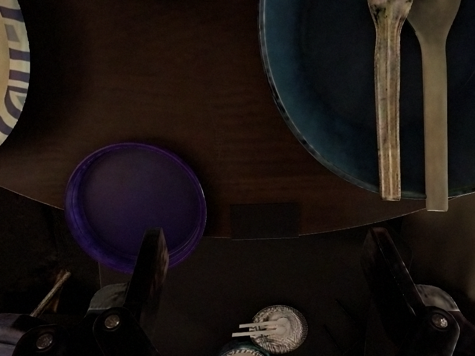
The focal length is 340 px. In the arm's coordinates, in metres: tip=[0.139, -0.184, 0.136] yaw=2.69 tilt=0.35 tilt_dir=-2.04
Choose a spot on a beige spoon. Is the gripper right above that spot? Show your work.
Beige spoon: at (429, 24)
Spot straight below the gripper: (253, 172)
Error right in the image ≈ 0.095 m
Error up in the image ≈ 0.092 m
Image right, in the arm's axes = (cos(yaw), sin(yaw)) = (cos(2.69), sin(2.69)) = (-0.900, 0.436)
Image up, in the arm's axes = (-sin(yaw), cos(yaw)) = (-0.436, -0.900)
Move = error right × image right + error up × image up = 0.095 × (-0.900, 0.436) + 0.092 × (-0.436, -0.900) = (-0.126, -0.041) m
Goal = tip + move = (0.139, -0.184) + (-0.126, -0.041) = (0.013, -0.225) m
Distance to move = √((-0.126)² + (-0.041)²) = 0.133 m
Lined up (within 0.02 m)? 0.133 ≥ 0.02, so no
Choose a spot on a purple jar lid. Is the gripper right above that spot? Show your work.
Purple jar lid: at (146, 177)
Spot straight below the gripper: (253, 172)
Error right in the image ≈ -0.074 m
Error up in the image ≈ -0.003 m
Image right, in the arm's axes = (cos(yaw), sin(yaw)) = (cos(2.69), sin(2.69)) = (-0.900, 0.436)
Image up, in the arm's axes = (-sin(yaw), cos(yaw)) = (-0.436, -0.900)
Move = error right × image right + error up × image up = -0.074 × (-0.900, 0.436) + (-0.003) × (-0.436, -0.900) = (0.068, -0.030) m
Goal = tip + move = (0.139, -0.184) + (0.068, -0.030) = (0.207, -0.214) m
Distance to move = √(0.068² + (-0.030)²) = 0.074 m
Lined up (within 0.02 m)? 0.074 ≥ 0.02, so no
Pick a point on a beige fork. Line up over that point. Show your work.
Beige fork: at (386, 30)
Spot straight below the gripper: (253, 172)
Error right in the image ≈ 0.065 m
Error up in the image ≈ 0.087 m
Image right, in the arm's axes = (cos(yaw), sin(yaw)) = (cos(2.69), sin(2.69)) = (-0.900, 0.436)
Image up, in the arm's axes = (-sin(yaw), cos(yaw)) = (-0.436, -0.900)
Move = error right × image right + error up × image up = 0.065 × (-0.900, 0.436) + 0.087 × (-0.436, -0.900) = (-0.096, -0.050) m
Goal = tip + move = (0.139, -0.184) + (-0.096, -0.050) = (0.043, -0.234) m
Distance to move = √((-0.096)² + (-0.050)²) = 0.108 m
Lined up before moving (within 0.02 m)? 0.108 ≥ 0.02, so no
